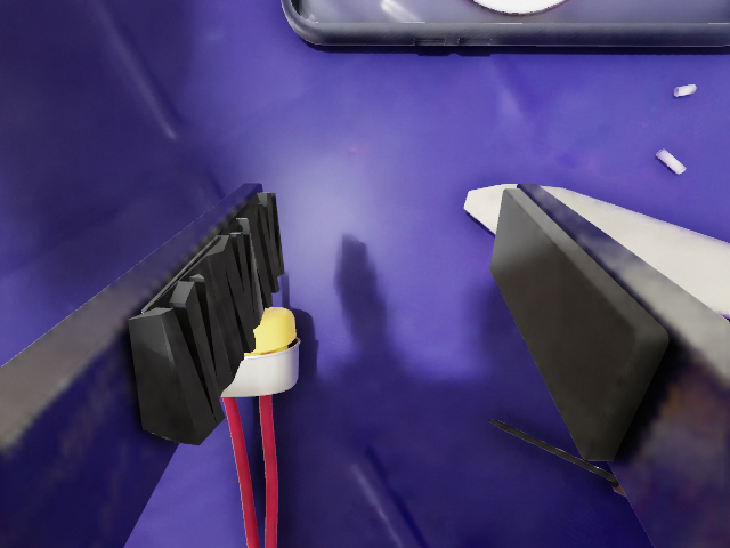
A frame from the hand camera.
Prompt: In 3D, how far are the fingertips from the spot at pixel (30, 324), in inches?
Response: 5.9 inches in a straight line.

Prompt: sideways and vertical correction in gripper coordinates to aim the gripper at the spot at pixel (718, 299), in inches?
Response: Shift 4.1 inches right and 1.3 inches down.

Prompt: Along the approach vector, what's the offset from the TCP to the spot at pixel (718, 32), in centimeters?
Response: 6.3 centimeters.

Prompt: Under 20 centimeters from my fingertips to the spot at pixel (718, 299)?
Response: Yes

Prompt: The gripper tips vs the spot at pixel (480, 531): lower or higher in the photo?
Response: The gripper tips are higher in the photo.

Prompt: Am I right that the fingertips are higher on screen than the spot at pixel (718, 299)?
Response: Yes.

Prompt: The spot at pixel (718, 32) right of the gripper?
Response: Yes

